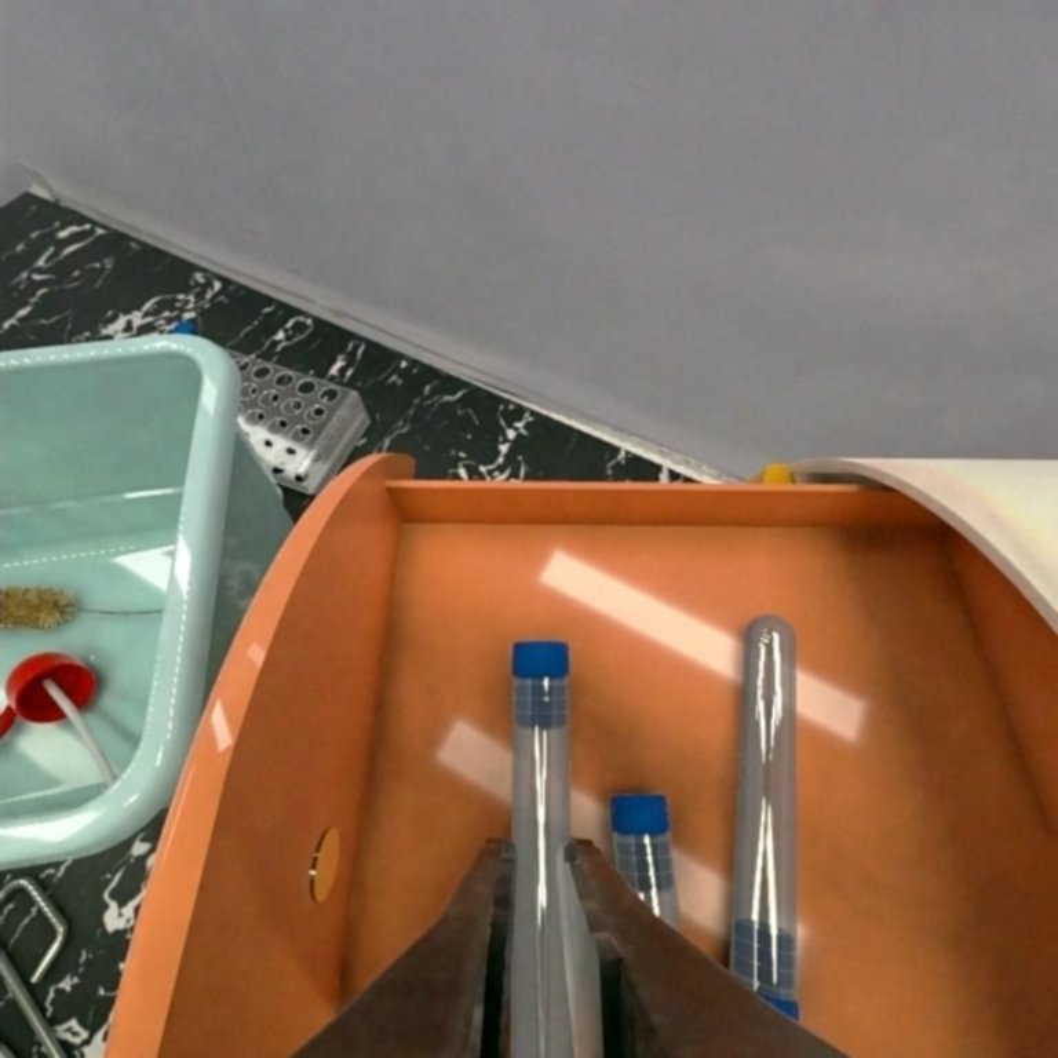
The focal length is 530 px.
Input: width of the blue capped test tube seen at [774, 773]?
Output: About 1.2 centimeters.
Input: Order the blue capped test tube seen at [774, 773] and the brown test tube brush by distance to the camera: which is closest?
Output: The blue capped test tube.
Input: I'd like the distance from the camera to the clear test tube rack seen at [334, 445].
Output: About 37.4 centimeters.
